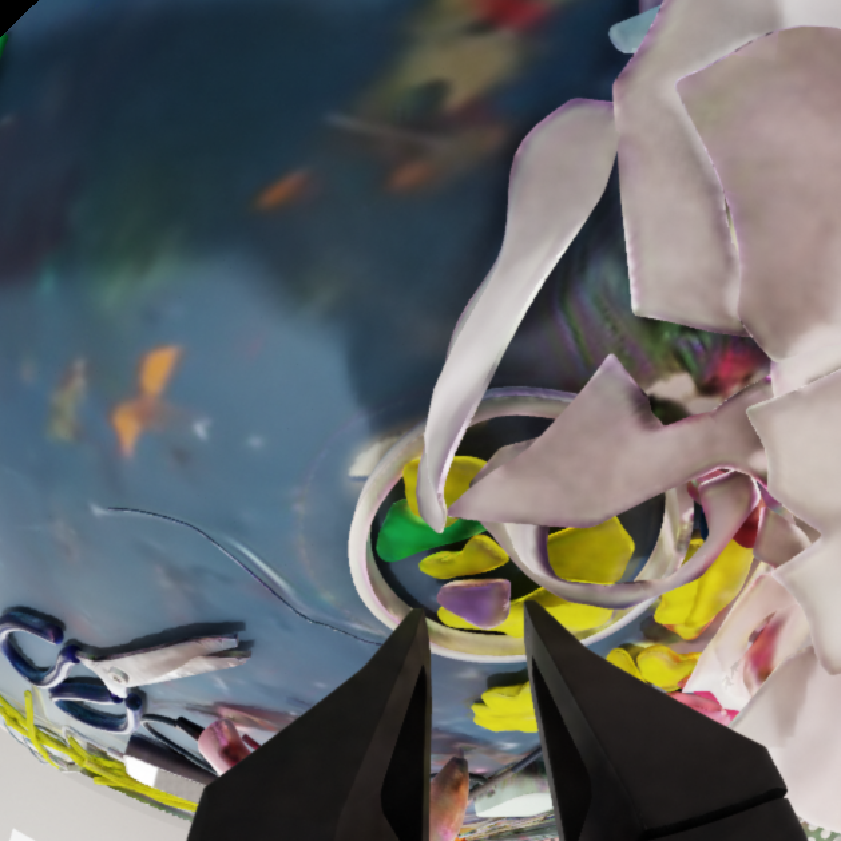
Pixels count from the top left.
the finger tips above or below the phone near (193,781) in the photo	above
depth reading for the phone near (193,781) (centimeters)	20.4
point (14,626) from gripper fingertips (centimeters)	22.7
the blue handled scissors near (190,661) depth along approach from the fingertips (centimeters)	1.5
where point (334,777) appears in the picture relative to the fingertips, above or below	below
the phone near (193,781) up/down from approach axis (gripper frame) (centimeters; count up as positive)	-17.7
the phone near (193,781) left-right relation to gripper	left
